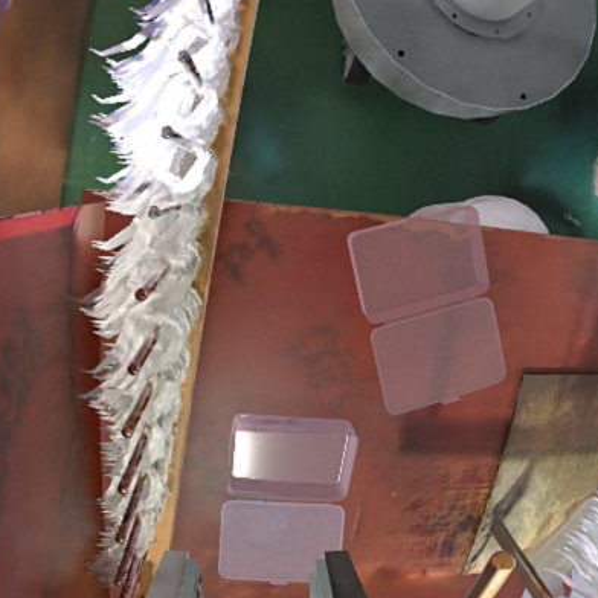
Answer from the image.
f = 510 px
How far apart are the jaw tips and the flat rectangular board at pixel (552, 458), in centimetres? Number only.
37.7
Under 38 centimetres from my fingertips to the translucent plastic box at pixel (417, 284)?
Yes.
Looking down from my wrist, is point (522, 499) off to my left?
No.
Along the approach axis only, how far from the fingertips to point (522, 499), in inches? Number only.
10.4
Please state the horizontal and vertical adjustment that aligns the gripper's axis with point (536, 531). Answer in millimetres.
249 right, 197 down
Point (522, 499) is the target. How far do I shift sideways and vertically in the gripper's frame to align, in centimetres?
22.4 right, 15.6 down
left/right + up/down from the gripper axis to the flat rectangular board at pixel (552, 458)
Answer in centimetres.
24.5 right, 11.9 down
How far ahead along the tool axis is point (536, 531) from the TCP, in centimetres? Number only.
26.7
